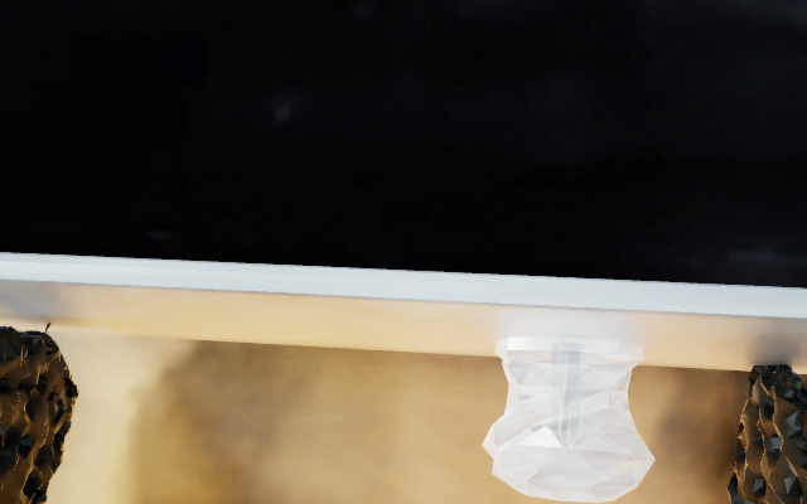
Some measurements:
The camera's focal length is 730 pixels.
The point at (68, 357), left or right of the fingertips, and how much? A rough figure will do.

Around 5 cm left.

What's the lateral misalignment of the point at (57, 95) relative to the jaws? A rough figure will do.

4 cm left or so.

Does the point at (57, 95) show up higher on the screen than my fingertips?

Yes.

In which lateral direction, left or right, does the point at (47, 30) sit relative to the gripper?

I'm going with left.

